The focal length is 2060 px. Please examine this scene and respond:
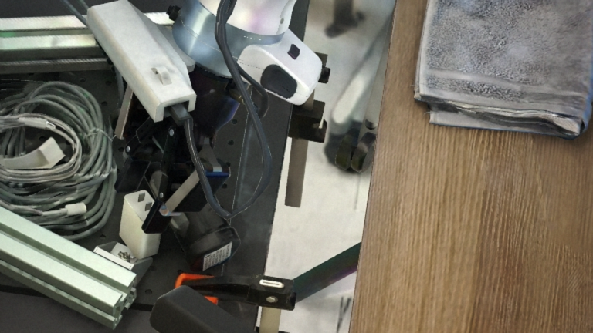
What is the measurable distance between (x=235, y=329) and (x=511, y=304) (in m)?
0.467

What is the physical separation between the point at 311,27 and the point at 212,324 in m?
1.532

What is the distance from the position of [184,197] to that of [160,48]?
0.139 meters

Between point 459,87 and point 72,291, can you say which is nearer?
point 72,291

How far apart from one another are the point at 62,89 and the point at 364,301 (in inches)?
14.07

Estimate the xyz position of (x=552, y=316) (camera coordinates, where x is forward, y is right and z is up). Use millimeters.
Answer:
(1879, 234, -137)

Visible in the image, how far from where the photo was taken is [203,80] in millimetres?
1723

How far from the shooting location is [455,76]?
201.0 centimetres

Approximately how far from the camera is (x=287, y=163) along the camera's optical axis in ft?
9.285

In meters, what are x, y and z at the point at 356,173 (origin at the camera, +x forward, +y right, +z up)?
(2.829, 0.082, -0.009)

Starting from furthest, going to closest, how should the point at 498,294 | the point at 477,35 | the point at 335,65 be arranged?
the point at 335,65 → the point at 477,35 → the point at 498,294

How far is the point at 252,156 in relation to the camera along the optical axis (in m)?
1.950

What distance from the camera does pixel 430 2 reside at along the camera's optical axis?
205.1 cm

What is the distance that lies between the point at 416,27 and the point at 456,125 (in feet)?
0.421

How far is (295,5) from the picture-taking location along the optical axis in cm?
206.2

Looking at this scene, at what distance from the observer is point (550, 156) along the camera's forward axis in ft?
6.515

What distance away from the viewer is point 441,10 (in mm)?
2050

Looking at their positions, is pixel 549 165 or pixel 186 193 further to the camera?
pixel 549 165

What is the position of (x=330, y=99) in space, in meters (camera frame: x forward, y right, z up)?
(2.901, 0.047, 0.095)

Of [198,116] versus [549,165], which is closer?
[198,116]

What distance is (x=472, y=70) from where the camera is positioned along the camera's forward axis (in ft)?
6.608

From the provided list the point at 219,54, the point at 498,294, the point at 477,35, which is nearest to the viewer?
the point at 219,54

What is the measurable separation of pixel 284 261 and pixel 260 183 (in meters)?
1.107
